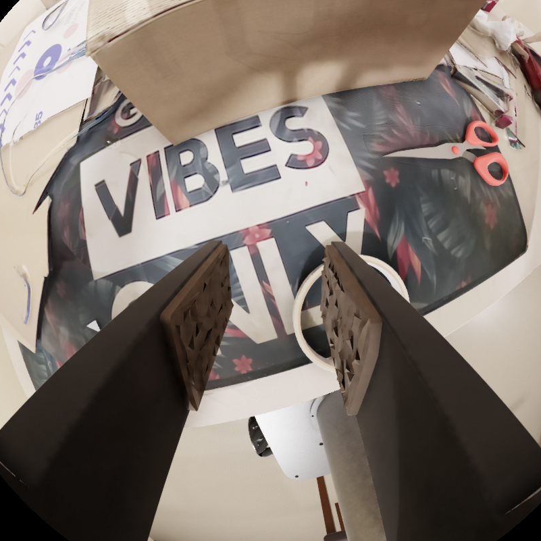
3D distance between the red handled scissors seen at (450,150) and the point at (472,178) ... 0.036 metres
which farther the point at (263,240) or the point at (164,376) ... the point at (263,240)
the red handled scissors seen at (450,150) z-depth ... 0.160 metres
the point at (277,350) distance from viewpoint ... 0.175 metres
the point at (88,44) distance from lens ... 0.057 metres
